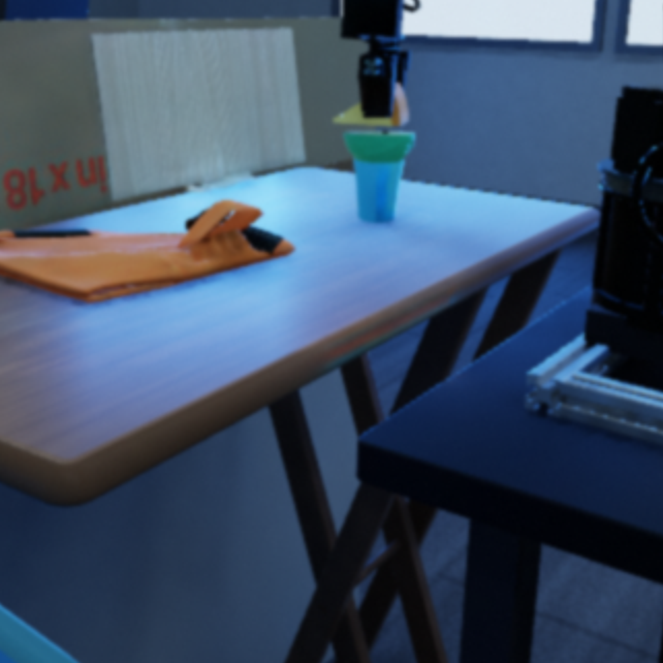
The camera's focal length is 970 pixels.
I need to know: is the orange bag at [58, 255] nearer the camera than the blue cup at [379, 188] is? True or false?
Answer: True
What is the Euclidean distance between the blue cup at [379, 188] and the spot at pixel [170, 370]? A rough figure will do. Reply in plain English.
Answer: The segment joining the blue cup at [379, 188] and the spot at pixel [170, 370] has a length of 37 cm.
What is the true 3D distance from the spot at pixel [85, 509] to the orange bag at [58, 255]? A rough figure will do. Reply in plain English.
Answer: From the spot at pixel [85, 509] to the orange bag at [58, 255] it is 35 cm.
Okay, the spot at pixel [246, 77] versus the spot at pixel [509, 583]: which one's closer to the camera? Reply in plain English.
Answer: For the spot at pixel [246, 77] versus the spot at pixel [509, 583], closer to the camera is the spot at pixel [509, 583].
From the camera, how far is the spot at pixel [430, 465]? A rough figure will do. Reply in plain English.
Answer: The spot at pixel [430, 465] sits 47 cm from the camera.
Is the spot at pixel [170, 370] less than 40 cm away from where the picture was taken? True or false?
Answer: False
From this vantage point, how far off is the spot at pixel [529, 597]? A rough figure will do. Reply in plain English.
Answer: The depth of the spot at pixel [529, 597] is 49 cm.
